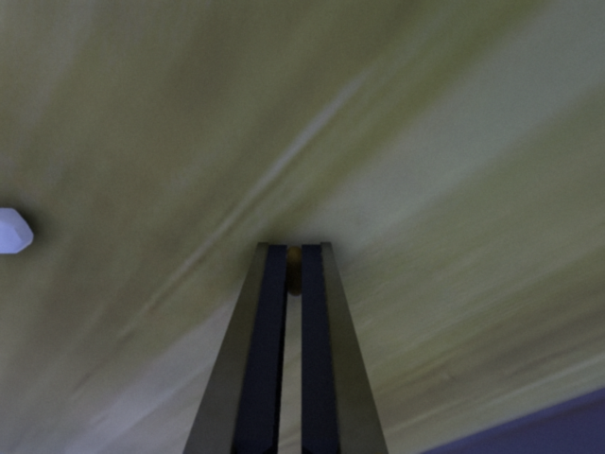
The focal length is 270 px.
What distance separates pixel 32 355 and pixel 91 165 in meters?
0.134

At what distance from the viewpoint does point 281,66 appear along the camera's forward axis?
80 mm

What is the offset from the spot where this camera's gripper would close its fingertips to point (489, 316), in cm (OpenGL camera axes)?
(9.6, -2.7, -2.1)

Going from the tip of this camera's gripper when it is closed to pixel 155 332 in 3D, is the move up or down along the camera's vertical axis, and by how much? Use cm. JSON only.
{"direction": "down", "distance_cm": 3.8}

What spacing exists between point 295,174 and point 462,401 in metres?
0.188

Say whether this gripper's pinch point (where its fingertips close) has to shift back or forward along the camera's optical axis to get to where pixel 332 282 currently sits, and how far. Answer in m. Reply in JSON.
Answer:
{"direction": "back", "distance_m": 0.024}

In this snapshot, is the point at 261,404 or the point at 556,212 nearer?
the point at 261,404

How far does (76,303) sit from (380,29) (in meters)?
0.168

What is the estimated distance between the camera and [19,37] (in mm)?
76

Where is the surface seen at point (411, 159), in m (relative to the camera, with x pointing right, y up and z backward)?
(0.038, 0.023, -0.094)

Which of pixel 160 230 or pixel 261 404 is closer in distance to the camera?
pixel 261 404

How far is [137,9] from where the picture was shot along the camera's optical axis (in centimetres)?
7.3

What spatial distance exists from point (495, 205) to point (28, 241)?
0.587 feet

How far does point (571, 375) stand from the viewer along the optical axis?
162 mm

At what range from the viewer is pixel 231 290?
12.7 cm

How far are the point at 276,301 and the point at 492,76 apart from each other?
0.093 metres

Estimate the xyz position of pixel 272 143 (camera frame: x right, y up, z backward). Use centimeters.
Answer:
(-1.0, 2.8, -9.1)

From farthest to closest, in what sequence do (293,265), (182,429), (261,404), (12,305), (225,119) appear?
(182,429), (12,305), (293,265), (225,119), (261,404)

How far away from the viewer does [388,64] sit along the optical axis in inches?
3.13

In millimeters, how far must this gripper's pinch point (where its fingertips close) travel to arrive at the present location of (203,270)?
41

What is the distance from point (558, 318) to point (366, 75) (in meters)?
0.151

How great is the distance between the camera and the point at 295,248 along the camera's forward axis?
0.108 metres

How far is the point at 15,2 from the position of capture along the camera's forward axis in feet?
0.237

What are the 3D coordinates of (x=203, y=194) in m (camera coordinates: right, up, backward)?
(-0.036, 0.012, -0.101)

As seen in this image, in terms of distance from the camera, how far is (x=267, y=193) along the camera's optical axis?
0.101m

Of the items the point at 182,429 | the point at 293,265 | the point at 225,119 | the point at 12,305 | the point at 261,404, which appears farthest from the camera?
the point at 182,429
